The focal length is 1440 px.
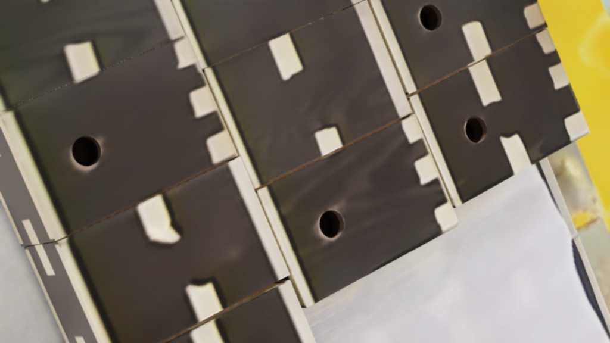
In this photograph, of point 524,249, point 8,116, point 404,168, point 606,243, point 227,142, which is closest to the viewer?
point 8,116

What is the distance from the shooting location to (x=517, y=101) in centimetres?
165.1

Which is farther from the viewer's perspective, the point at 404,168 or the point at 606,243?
the point at 606,243

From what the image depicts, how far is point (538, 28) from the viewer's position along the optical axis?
1.675 metres

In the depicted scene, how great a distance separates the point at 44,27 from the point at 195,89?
6.55 inches

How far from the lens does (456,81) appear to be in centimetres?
161.4

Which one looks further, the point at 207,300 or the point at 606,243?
the point at 606,243

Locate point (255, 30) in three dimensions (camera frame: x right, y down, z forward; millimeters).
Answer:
(-51, -148, 1500)

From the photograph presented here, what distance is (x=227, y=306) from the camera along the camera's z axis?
145.6 cm

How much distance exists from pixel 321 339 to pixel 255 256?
0.648ft

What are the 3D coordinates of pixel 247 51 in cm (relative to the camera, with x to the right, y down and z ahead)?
(-6.0, -12.5, 149.3)

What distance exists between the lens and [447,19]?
161.5 cm

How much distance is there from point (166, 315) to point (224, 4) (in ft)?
1.071

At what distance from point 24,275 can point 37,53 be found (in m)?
0.239

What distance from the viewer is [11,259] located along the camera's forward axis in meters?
1.470

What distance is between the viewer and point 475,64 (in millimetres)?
1628

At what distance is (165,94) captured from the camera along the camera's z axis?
1.445m
